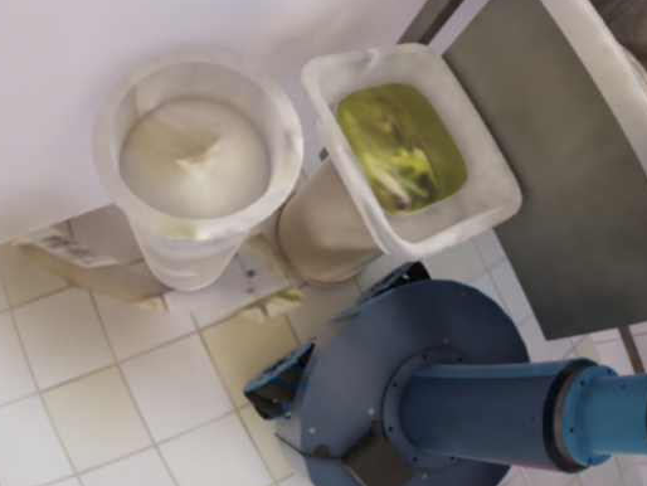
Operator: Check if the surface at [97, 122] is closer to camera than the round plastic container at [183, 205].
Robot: Yep.
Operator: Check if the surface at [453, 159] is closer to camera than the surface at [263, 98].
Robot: Nope.
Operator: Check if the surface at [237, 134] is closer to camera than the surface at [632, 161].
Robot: Nope.
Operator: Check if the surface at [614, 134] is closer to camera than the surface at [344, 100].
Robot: Yep.
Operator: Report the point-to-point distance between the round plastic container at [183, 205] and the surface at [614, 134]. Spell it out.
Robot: Six hundred millimetres.
